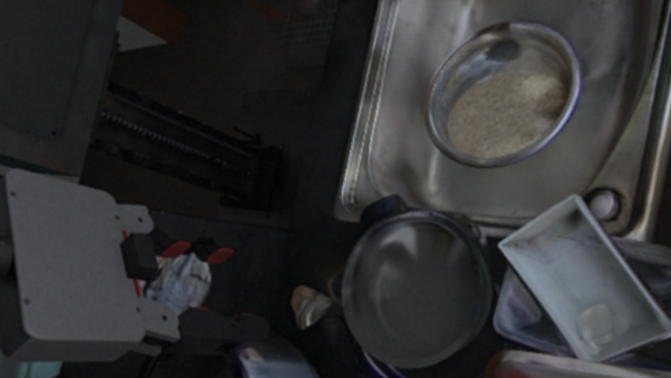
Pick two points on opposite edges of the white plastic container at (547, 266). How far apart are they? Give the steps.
True size ≈ 15.3 cm
Edge pixels: (538, 216), (633, 352)
Apparent size = √((633 - 538)² + (352 - 216)²) = 166 px
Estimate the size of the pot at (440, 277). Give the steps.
True size ≈ 18.9 cm
Edge pixels: (380, 360), (446, 218)
Apparent size = √((446 - 380)² + (360 - 218)²) = 157 px
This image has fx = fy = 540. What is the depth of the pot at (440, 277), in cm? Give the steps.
Depth = focal length · true size / apparent size = 540 · 18.9 / 157 = 65.0 cm
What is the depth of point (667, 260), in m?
0.507
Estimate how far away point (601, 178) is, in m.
0.609
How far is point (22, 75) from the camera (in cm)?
71.3
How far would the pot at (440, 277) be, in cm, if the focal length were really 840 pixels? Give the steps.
Depth = focal length · true size / apparent size = 840 · 18.9 / 157 = 101.1 cm
